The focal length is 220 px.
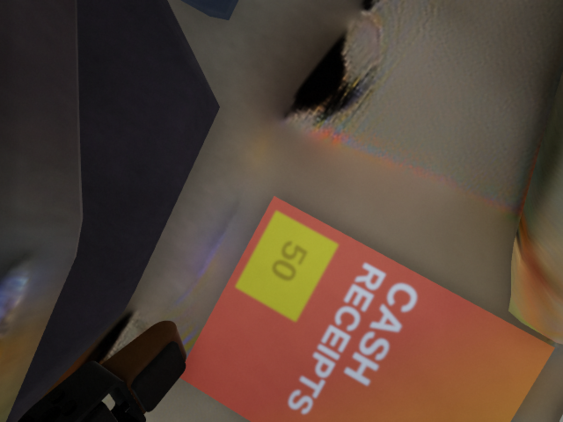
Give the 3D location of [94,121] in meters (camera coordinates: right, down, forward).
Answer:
(-0.085, -0.041, 0.103)

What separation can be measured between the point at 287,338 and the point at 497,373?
4.12 inches

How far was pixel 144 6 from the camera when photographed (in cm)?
9.5

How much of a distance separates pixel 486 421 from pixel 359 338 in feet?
0.24

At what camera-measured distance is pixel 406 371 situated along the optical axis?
0.350ft

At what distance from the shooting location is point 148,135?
0.10 meters

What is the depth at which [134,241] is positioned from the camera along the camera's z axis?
106mm

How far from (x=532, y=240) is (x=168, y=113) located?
0.17m

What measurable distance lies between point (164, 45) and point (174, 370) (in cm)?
14.9

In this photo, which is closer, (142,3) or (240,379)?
(142,3)

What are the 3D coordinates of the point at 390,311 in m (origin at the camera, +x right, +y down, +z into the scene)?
(0.056, 0.051, 0.108)

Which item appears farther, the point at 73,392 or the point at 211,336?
the point at 211,336

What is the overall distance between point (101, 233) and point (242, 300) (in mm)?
74

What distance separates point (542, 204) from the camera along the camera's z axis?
8.9 cm

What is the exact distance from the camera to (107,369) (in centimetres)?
9.7

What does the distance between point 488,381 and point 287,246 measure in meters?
0.12

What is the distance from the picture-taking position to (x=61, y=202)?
6.5 centimetres

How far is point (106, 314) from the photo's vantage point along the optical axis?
0.380 ft

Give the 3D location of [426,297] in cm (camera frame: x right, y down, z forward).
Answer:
(7.3, 4.4, 10.6)

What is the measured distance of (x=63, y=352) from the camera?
111 millimetres
